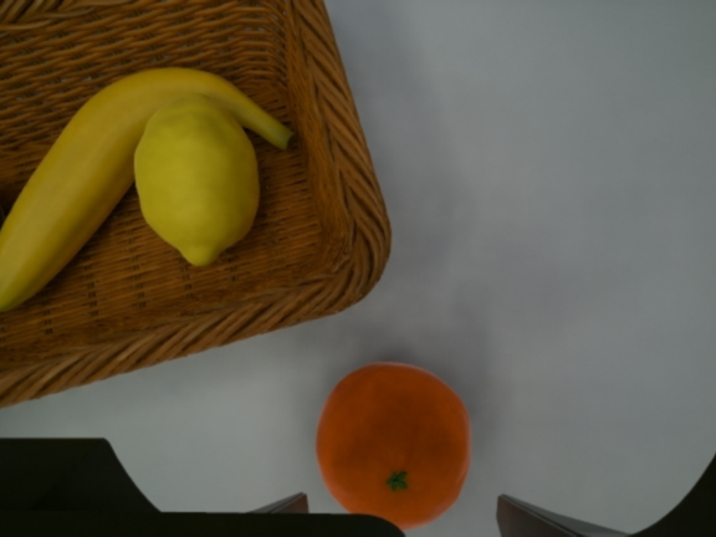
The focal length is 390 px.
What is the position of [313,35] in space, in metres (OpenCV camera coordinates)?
(-0.020, -0.105, 0.176)

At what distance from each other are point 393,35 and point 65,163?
20.7 centimetres

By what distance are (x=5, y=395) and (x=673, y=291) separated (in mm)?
328

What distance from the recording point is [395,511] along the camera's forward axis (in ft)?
0.511

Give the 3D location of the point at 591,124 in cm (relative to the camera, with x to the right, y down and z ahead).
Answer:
(14.4, -8.9, 23.4)

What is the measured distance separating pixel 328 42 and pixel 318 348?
0.513ft

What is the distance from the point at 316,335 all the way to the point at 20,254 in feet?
0.517

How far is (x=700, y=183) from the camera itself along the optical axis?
8.74 inches

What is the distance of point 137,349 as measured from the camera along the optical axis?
0.159 meters

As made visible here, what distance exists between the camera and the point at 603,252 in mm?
220

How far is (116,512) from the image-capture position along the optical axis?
0.133ft

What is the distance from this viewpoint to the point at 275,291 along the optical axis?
6.44 inches

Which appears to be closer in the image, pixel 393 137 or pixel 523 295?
pixel 523 295

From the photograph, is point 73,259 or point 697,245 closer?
point 697,245

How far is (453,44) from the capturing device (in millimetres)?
251

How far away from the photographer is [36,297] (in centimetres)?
24.0

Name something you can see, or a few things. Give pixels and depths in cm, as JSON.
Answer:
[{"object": "yellow lemon", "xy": [188, 169], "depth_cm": 17.4}, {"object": "orange tangerine", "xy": [394, 470], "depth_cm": 15.4}, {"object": "yellow banana", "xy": [76, 168], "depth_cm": 20.8}]
